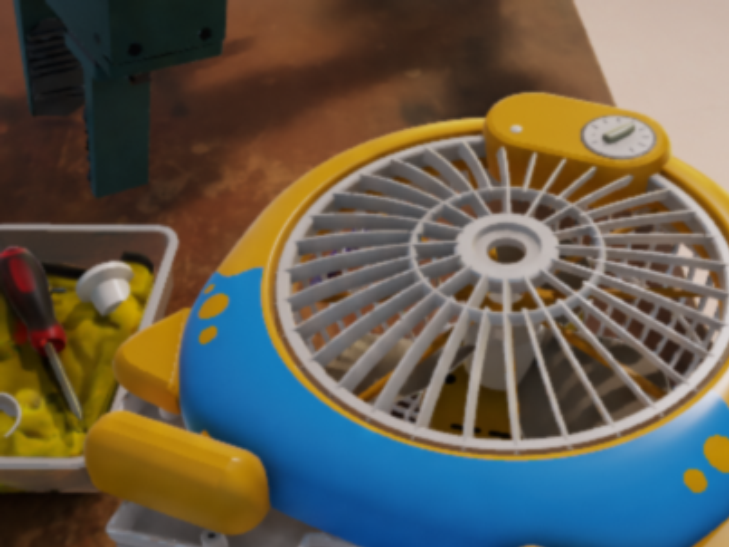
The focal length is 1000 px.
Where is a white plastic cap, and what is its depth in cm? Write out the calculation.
Position in the image: (94, 281)
Opposite edges: (90, 302), (124, 263)
Size in pixels = √((124 - 90)² + (302 - 263)²) = 52 px
True size ≈ 2.7 cm
Depth = focal length · true size / size in pixels = 1000 · 2.7 / 52 = 51.9 cm
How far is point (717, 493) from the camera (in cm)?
33.8
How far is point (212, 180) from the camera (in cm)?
64.7
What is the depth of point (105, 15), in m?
0.33
